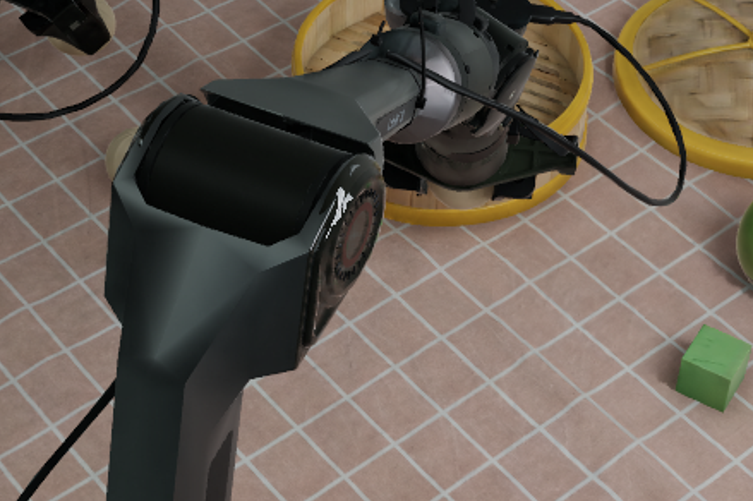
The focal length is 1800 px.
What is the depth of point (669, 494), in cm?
109.0
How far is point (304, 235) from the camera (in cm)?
69.3
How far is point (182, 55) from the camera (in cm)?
139.1
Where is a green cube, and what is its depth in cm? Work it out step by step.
Location: (697, 380)
Edges: (697, 401), (728, 334)
Apparent size = √((728 - 697)² + (401 - 334)²) = 74 px
True size ≈ 4.7 cm
Depth = focal length · true size / apparent size = 1800 · 4.7 / 74 = 114.3 cm
